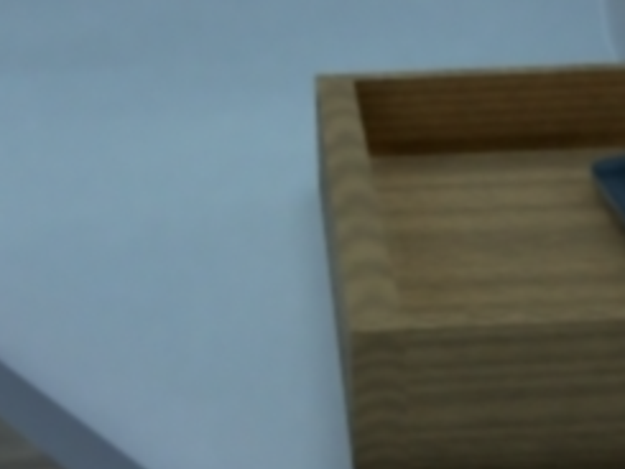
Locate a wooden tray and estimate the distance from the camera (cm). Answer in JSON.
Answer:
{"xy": [452, 95], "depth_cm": 59.9}

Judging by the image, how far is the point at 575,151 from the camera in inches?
23.62

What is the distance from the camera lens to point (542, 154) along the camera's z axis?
59.9 cm

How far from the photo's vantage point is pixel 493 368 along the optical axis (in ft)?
1.358

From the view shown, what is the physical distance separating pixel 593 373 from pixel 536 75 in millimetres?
193

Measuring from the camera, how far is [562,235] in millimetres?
530

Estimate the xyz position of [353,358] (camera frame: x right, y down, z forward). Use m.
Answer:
(0.006, 0.018, 0.413)

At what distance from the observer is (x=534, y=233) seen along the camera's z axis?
0.533 metres

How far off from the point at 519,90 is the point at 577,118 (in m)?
0.014

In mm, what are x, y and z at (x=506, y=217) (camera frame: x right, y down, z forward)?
(38, -3, 545)

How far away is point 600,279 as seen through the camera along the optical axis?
0.499 meters

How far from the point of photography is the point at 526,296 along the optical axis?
489 mm

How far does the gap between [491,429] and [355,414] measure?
0.80 inches

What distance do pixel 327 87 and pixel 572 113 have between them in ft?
0.177

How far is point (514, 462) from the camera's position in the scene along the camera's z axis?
0.418 m
